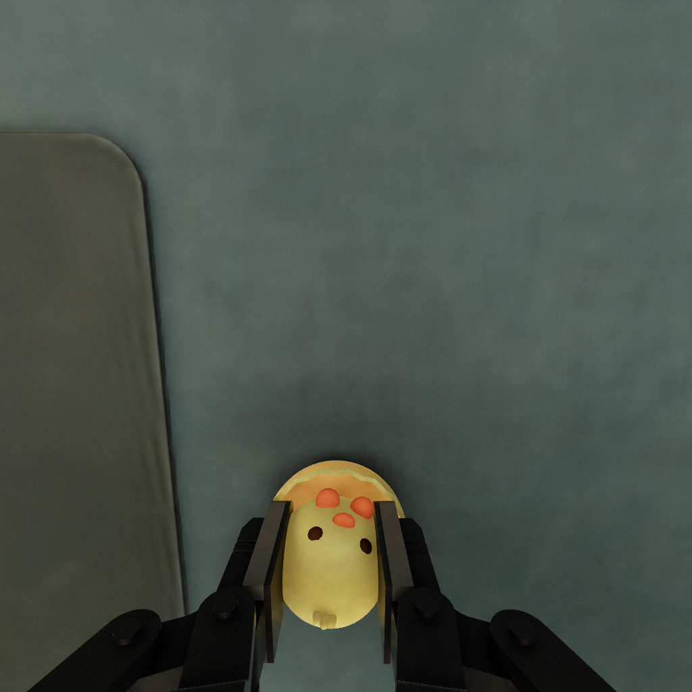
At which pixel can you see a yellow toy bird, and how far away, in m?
[339, 580], 0.107 m

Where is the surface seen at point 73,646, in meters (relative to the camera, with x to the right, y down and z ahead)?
(-0.106, 0.117, 0.160)

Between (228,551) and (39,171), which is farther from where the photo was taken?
(228,551)

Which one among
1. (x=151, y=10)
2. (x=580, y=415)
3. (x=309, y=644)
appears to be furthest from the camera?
(x=309, y=644)

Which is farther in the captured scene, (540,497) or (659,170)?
(540,497)

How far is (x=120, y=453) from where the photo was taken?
143mm

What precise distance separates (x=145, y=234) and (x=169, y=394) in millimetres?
53

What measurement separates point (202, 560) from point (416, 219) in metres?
0.146

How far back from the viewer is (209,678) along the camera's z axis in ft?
0.239

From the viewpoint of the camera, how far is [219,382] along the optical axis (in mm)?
140

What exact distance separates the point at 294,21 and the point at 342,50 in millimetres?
16

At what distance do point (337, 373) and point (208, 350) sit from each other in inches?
1.74

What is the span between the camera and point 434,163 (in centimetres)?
12.6

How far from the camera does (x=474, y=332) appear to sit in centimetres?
13.7

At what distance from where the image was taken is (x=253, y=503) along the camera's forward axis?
150 mm

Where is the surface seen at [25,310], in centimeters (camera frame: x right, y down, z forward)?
(-10.4, -1.1, 13.2)

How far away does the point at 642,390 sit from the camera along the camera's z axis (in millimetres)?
141

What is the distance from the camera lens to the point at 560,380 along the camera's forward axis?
14.0cm
